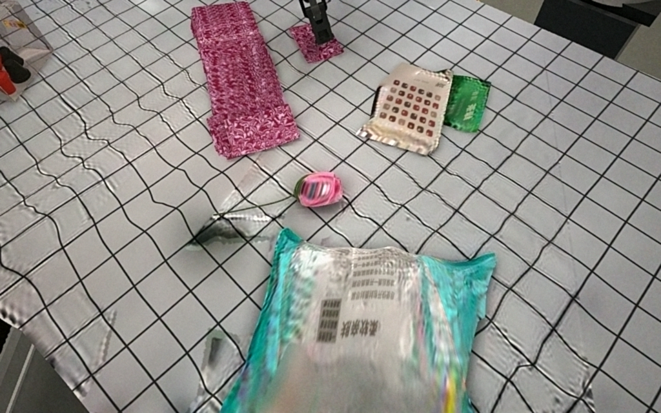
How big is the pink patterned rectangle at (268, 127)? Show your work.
Actual span ≈ 8.8 cm
Edge pixels: (228, 138), (294, 121)
Span in the image = √((294 - 228)² + (138 - 121)²) = 68 px
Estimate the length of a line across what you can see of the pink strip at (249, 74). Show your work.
Actual span ≈ 9.9 cm
Edge pixels: (207, 82), (276, 70)
Span in the image = √((276 - 207)² + (82 - 70)²) = 70 px
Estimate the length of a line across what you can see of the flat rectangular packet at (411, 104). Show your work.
Actual span ≈ 9.7 cm
Edge pixels: (375, 93), (444, 114)
Span in the image = √((444 - 375)² + (114 - 93)²) = 72 px
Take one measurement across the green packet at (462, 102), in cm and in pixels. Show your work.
Actual span ≈ 4.8 cm
Edge pixels: (448, 99), (484, 108)
Span in the image = √((484 - 448)² + (108 - 99)²) = 37 px
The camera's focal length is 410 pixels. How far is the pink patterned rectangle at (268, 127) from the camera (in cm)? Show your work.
Depth = focal length × actual span / span in the image = 410 × 8.8 / 68 = 53.1 cm
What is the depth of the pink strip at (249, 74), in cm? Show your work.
Depth = focal length × actual span / span in the image = 410 × 9.9 / 70 = 58.0 cm
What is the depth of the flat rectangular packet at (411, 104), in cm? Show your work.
Depth = focal length × actual span / span in the image = 410 × 9.7 / 72 = 55.2 cm
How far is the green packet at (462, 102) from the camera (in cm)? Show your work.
Depth = focal length × actual span / span in the image = 410 × 4.8 / 37 = 53.2 cm
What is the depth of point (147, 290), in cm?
43.4
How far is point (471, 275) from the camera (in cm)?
41.2
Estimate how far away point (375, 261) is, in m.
0.403
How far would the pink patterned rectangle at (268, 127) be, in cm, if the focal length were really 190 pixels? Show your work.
Depth = focal length × actual span / span in the image = 190 × 8.8 / 68 = 24.6 cm
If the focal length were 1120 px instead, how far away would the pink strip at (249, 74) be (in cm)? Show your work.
Depth = focal length × actual span / span in the image = 1120 × 9.9 / 70 = 158.4 cm
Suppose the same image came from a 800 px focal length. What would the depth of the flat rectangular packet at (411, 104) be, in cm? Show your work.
Depth = focal length × actual span / span in the image = 800 × 9.7 / 72 = 107.8 cm
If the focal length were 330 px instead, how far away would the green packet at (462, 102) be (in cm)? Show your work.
Depth = focal length × actual span / span in the image = 330 × 4.8 / 37 = 42.8 cm
